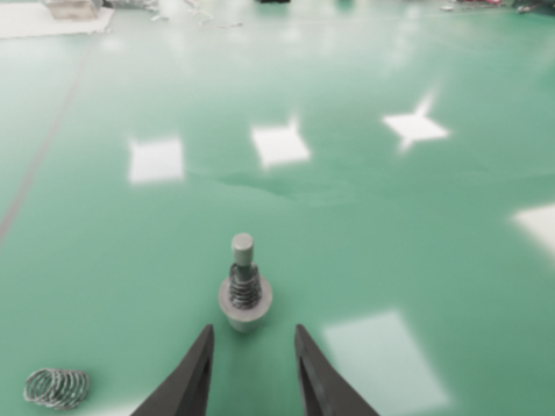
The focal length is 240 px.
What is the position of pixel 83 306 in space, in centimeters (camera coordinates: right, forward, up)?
(-13.4, 14.2, -6.8)

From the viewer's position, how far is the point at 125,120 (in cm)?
31.6

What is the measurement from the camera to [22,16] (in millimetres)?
668

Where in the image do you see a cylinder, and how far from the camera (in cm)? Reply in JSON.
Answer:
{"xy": [239, 316], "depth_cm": 11.9}

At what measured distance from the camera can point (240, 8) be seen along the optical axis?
850 millimetres

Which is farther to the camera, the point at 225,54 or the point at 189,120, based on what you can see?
the point at 225,54

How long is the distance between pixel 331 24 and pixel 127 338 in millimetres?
863

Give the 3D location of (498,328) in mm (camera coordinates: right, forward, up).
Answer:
(143, 164, -81)

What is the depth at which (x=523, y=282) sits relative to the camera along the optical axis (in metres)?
0.192

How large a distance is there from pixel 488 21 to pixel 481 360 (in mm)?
1034

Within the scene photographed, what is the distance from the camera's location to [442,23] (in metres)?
0.789

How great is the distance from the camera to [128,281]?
15.8 cm

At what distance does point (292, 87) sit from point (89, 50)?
0.452 meters

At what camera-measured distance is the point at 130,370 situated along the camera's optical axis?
12.0 cm

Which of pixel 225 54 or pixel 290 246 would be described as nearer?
pixel 290 246

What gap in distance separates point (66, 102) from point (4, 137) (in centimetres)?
10.1

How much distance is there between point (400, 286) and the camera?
0.179m

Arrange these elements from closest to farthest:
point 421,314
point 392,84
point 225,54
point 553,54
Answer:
point 421,314 → point 392,84 → point 225,54 → point 553,54
